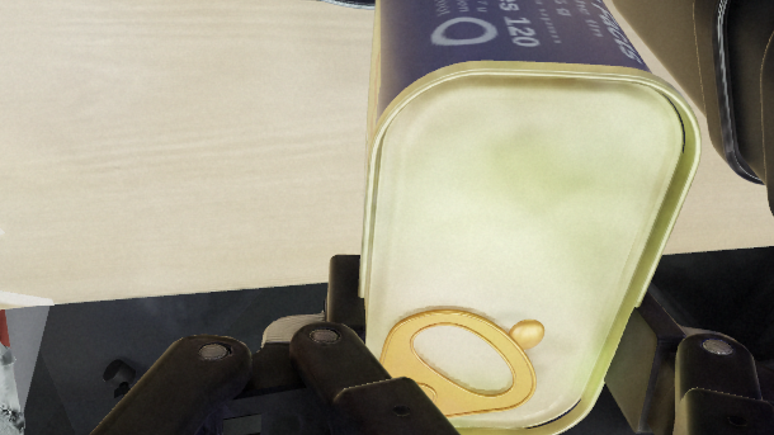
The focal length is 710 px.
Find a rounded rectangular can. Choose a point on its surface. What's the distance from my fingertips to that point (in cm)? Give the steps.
Where the fingertips would meet: pixel (472, 290), depth ≈ 17.3 cm
Rounded rectangular can: pixel (541, 274), depth ≈ 14.2 cm
Ahead = object depth - fingertip depth = 14.2 - 17.3 = -3.1 cm
Right of the fingertips ≈ 0.9 cm
Down from the fingertips ≈ -0.4 cm
Distance = sqrt(ahead^2 + right^2 + down^2) = sqrt((-3.1)^2 + 0.9^2 + (-0.4)^2) = 3.3 cm
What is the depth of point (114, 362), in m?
1.638
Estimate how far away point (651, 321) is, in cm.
13.8
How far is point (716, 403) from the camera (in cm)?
10.0
